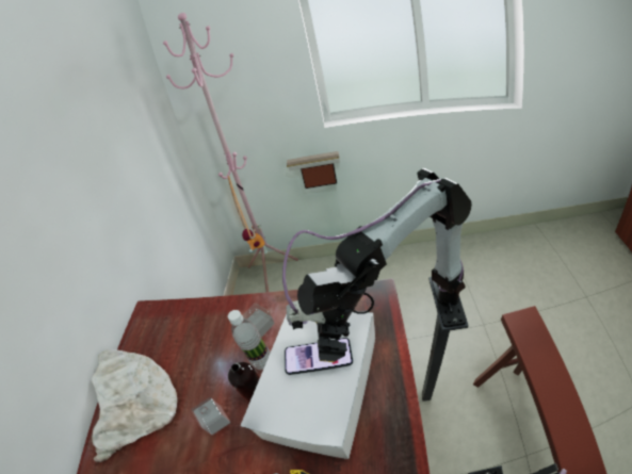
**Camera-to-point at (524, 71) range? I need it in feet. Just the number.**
4.8

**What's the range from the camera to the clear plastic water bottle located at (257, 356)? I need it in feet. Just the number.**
2.6

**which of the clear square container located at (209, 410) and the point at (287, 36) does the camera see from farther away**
point at (287, 36)

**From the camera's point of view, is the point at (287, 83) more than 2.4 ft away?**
yes

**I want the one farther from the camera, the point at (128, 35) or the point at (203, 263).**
point at (203, 263)

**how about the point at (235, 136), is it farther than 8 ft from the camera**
no

